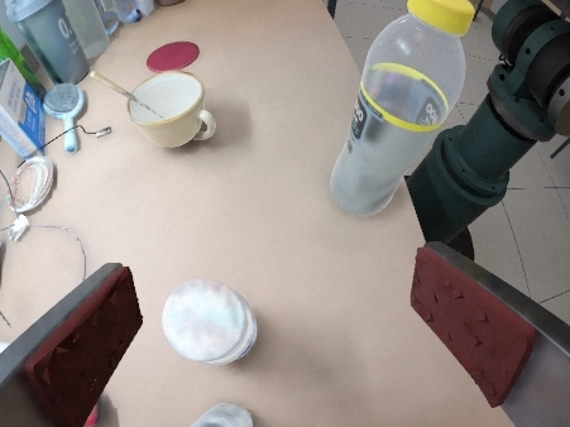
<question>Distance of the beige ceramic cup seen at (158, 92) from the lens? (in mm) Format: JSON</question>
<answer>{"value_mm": 332}</answer>
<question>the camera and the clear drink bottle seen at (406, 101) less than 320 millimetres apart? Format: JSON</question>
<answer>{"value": true}</answer>
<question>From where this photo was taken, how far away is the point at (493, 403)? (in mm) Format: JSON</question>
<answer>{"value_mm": 36}</answer>
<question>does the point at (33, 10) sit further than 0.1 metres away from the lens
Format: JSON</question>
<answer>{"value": true}</answer>
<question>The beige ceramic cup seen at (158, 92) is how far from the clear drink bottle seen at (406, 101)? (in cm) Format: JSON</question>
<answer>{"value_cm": 29.5}</answer>
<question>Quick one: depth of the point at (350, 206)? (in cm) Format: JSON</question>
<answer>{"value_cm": 30.5}</answer>
